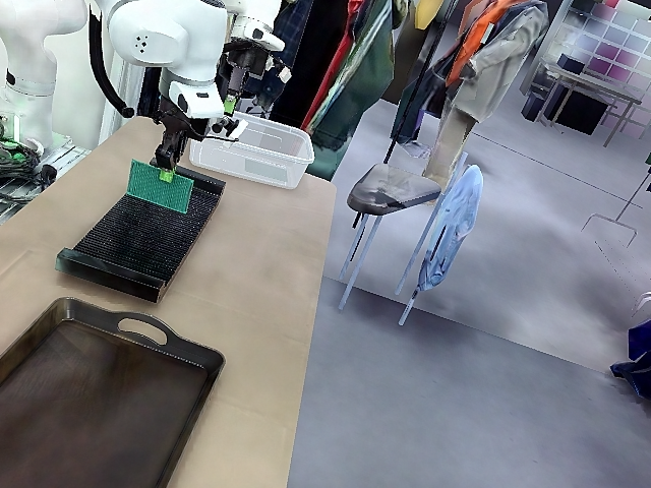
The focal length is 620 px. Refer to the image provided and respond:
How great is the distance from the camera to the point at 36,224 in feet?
3.830

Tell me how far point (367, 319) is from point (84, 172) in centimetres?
175.5

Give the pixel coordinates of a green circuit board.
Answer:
[143, 173]

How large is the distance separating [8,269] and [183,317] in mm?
298

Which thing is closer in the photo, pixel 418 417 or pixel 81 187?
pixel 81 187

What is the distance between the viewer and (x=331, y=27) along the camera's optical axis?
8.615 feet

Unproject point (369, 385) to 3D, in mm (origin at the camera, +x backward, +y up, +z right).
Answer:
(-2501, -571, 178)

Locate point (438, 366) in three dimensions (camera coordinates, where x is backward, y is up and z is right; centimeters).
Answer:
(-277.1, -54.7, 50.6)

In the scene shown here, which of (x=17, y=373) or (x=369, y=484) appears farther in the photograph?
(x=369, y=484)

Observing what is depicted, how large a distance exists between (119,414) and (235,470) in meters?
0.178

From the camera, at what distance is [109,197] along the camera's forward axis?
4.371ft

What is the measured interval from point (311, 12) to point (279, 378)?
1.993 metres

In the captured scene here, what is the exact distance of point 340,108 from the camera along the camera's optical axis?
2.704m

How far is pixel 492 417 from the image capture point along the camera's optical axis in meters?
2.593

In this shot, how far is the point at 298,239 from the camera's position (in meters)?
1.454

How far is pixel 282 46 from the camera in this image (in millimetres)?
1421

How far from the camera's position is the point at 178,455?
0.809m

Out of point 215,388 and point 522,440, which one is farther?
point 522,440
